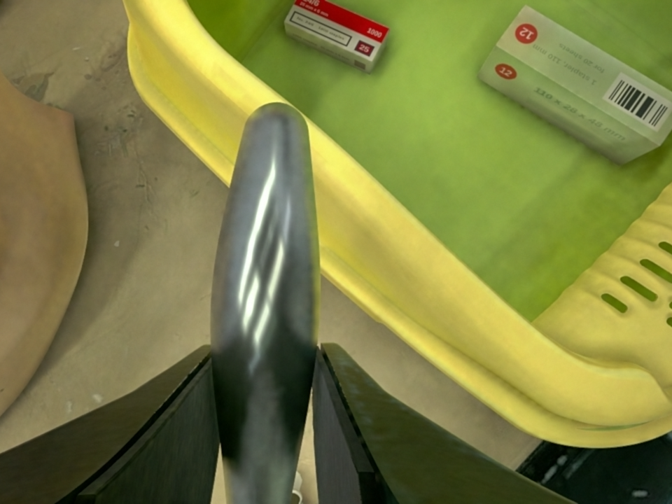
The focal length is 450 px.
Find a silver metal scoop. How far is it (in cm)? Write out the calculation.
Pixel: (283, 262)
Opposite edges: (210, 303), (320, 303)
Span in pixels = 320 - 210 = 110 px
Real span ≈ 1.9 cm
Depth = focal length * real span / span in pixels = 450 * 1.9 / 110 = 7.8 cm
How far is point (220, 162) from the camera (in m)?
0.236
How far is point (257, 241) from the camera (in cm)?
7.4
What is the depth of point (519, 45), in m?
0.276
